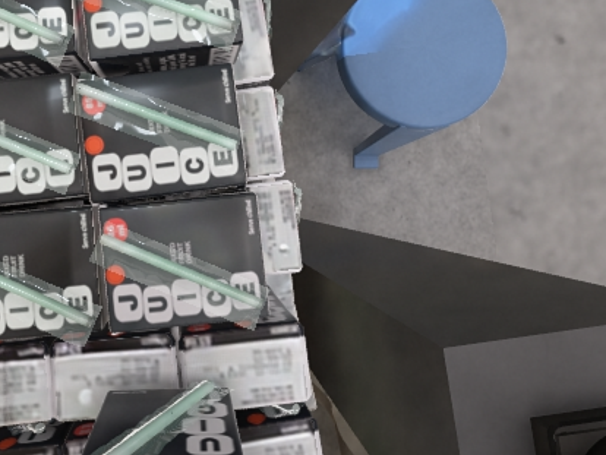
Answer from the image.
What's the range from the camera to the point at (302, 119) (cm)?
From the lens, the point at (302, 119) is about 120.8 cm away.
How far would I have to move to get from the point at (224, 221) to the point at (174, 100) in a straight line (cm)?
The point at (224, 221) and the point at (174, 100) sit about 5.0 cm from each other.
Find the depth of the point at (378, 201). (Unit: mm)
The range from the camera to the point at (378, 201) is 1288 mm.
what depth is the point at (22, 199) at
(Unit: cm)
The z-distance from the camera to the point at (22, 199) is 15.0 cm.
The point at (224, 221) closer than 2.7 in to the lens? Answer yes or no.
No
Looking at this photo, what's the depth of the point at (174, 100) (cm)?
In this image, the depth of the point at (174, 100) is roughly 16.2 cm.
